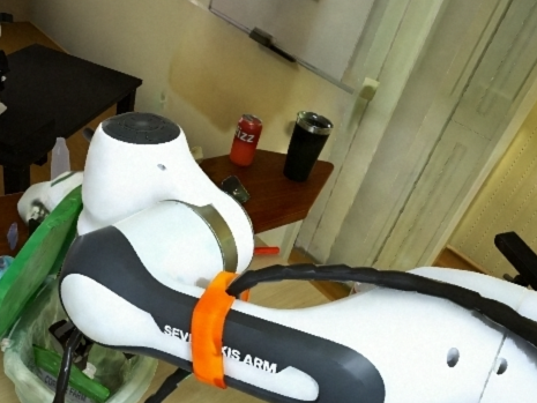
- the travel mug grip opening: 0.09m
- estimated 3D distance, the travel mug located at (312,131) to the closet door located at (528,16): 1.07m
- length (the travel mug): 0.19m
- distance from camera to the travel mug: 1.35m
